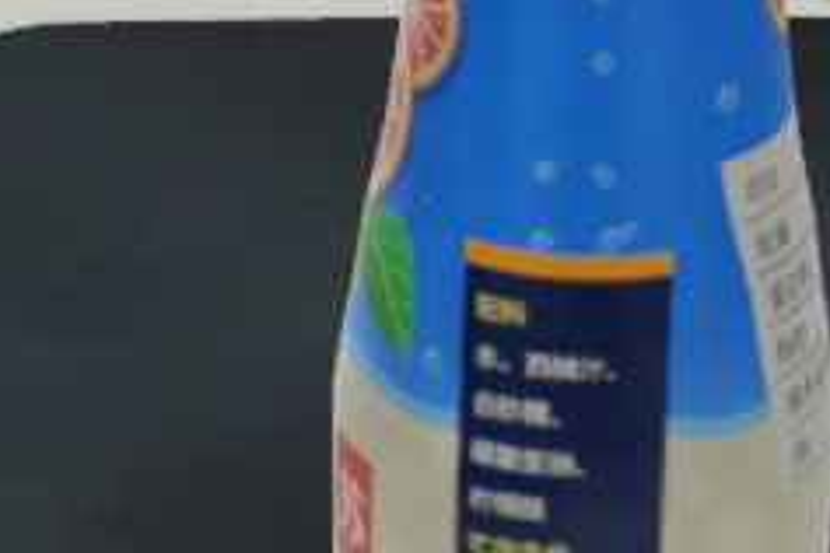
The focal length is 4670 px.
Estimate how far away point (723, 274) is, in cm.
60.6
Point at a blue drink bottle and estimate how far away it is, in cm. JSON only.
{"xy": [618, 404], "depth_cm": 60.4}
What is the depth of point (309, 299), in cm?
84.3
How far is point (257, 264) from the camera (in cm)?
85.5
